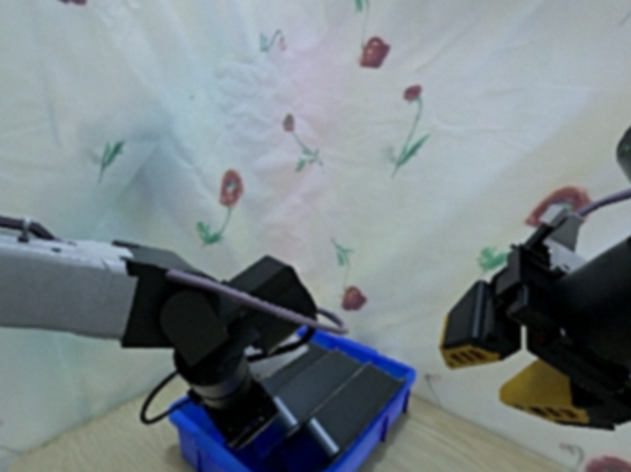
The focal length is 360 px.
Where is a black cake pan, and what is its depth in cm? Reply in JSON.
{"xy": [319, 442], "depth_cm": 45.9}
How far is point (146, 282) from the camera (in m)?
0.23
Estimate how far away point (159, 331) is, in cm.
24.4
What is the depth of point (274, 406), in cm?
38.7
